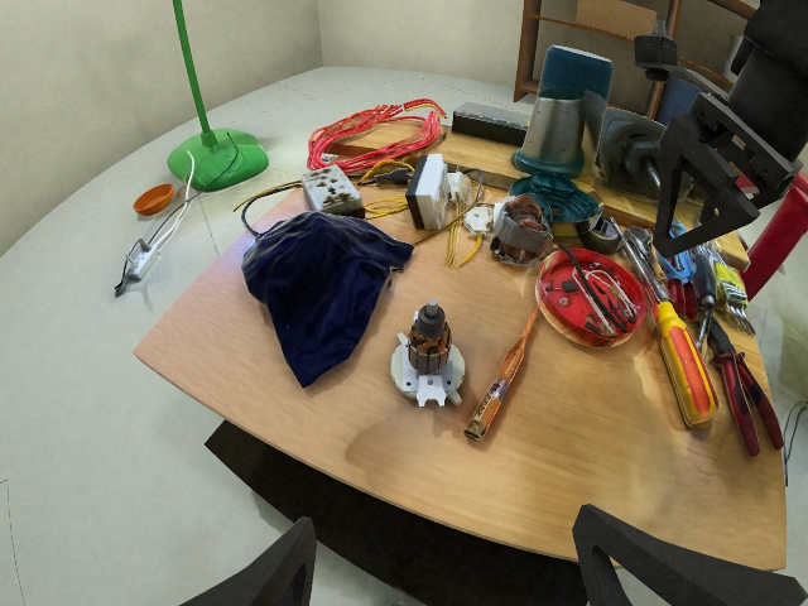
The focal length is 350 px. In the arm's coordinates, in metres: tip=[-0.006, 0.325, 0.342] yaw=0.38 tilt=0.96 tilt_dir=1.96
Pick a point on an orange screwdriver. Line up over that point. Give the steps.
Orange screwdriver: pixel (505, 373)
Spot straight below the gripper: (420, 552)
Offset right in the picture ≈ 0.058 m
Offset up in the picture ≈ 0.118 m
Picture right, in the arm's axes = (cos(yaw), sin(yaw)) = (cos(0.38), sin(0.38)) = (0.929, 0.371)
Picture up, in the arm's axes = (-sin(yaw), cos(yaw)) = (-0.371, 0.929)
Move = offset right × picture right + offset up × picture up = 0.058 × (0.929, 0.371) + 0.118 × (-0.371, 0.929) = (0.010, 0.131) m
Goal = tip + move = (-0.006, 0.325) + (0.010, 0.131) = (0.004, 0.456) m
Distance to move = √(0.010² + 0.131²) = 0.131 m
Lined up already (within 0.02 m)? 0.131 ≥ 0.02, so no
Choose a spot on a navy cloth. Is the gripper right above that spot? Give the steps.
Navy cloth: pixel (309, 284)
Spot straight below the gripper: (420, 552)
Offset right in the picture ≈ -0.090 m
Offset up in the picture ≈ 0.181 m
Picture right, in the arm's axes = (cos(yaw), sin(yaw)) = (cos(0.38), sin(0.38)) = (0.929, 0.371)
Picture up, in the arm's axes = (-sin(yaw), cos(yaw)) = (-0.371, 0.929)
Move = offset right × picture right + offset up × picture up = -0.090 × (0.929, 0.371) + 0.181 × (-0.371, 0.929) = (-0.151, 0.135) m
Goal = tip + move = (-0.006, 0.325) + (-0.151, 0.135) = (-0.157, 0.460) m
Distance to move = √((-0.151)² + 0.135²) = 0.203 m
Lined up (within 0.02 m)? 0.203 ≥ 0.02, so no
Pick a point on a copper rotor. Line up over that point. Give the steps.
Copper rotor: pixel (424, 354)
Spot straight below the gripper: (420, 552)
Offset right in the picture ≈ -0.003 m
Offset up in the picture ≈ 0.116 m
Picture right, in the arm's axes = (cos(yaw), sin(yaw)) = (cos(0.38), sin(0.38)) = (0.929, 0.371)
Picture up, in the arm's axes = (-sin(yaw), cos(yaw)) = (-0.371, 0.929)
Move = offset right × picture right + offset up × picture up = -0.003 × (0.929, 0.371) + 0.116 × (-0.371, 0.929) = (-0.046, 0.107) m
Goal = tip + move = (-0.006, 0.325) + (-0.046, 0.107) = (-0.052, 0.432) m
Distance to move = √((-0.046)² + 0.107²) = 0.116 m
Lined up already (within 0.02 m)? 0.116 ≥ 0.02, so no
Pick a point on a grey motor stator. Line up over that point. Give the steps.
Grey motor stator: pixel (513, 240)
Spot straight below the gripper: (420, 552)
Offset right in the picture ≈ 0.089 m
Offset up in the picture ≈ 0.256 m
Picture right, in the arm's axes = (cos(yaw), sin(yaw)) = (cos(0.38), sin(0.38)) = (0.929, 0.371)
Picture up, in the arm's axes = (-sin(yaw), cos(yaw)) = (-0.371, 0.929)
Move = offset right × picture right + offset up × picture up = 0.089 × (0.929, 0.371) + 0.256 × (-0.371, 0.929) = (-0.012, 0.271) m
Goal = tip + move = (-0.006, 0.325) + (-0.012, 0.271) = (-0.018, 0.596) m
Distance to move = √((-0.012)² + 0.271²) = 0.271 m
Lined up already (within 0.02 m)? 0.271 ≥ 0.02, so no
